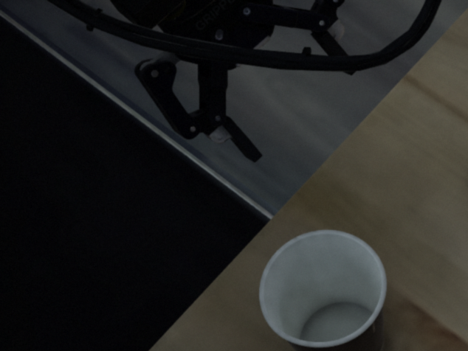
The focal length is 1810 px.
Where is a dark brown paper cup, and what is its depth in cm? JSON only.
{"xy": [332, 273], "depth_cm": 131.4}
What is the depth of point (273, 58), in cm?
107.3
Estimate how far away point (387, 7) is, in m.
2.509
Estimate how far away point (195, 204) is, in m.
2.410
